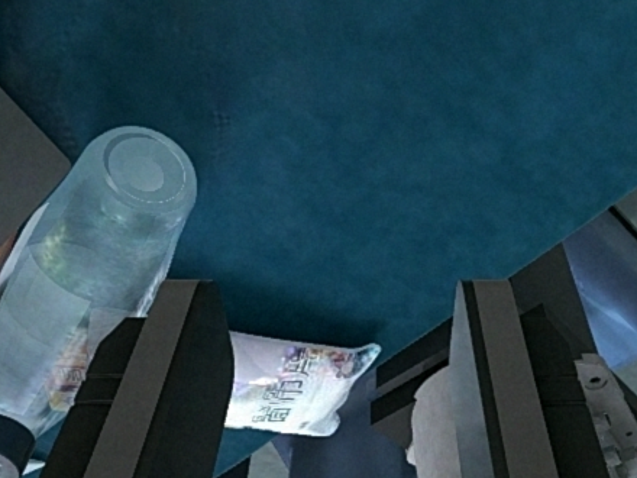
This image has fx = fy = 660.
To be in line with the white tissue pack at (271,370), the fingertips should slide 0.069m to the left.
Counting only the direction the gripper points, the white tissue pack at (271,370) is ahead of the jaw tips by 0.237m.
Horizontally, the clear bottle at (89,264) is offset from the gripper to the left.
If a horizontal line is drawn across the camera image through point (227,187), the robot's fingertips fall below it.
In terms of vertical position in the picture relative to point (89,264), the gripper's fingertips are further down.
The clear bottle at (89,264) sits 0.290m from the camera.
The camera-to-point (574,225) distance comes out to 0.430m.
